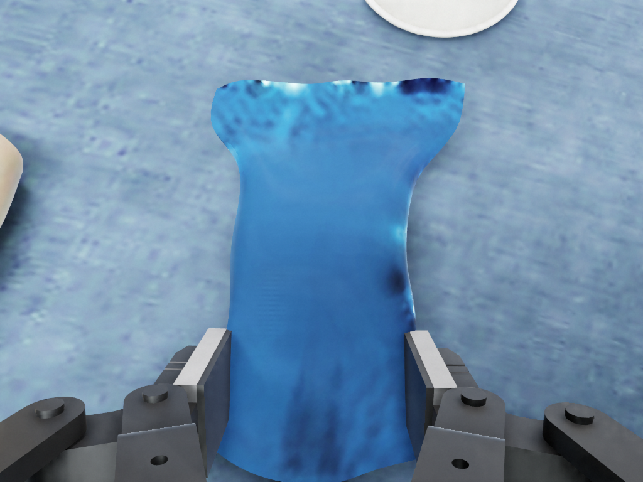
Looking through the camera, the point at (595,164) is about 204 mm away.
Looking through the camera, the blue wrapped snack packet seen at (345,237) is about 147 mm away.
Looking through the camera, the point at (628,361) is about 180 mm away.
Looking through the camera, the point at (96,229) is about 196 mm away.
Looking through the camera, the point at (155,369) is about 179 mm away.
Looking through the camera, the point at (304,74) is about 218 mm away.
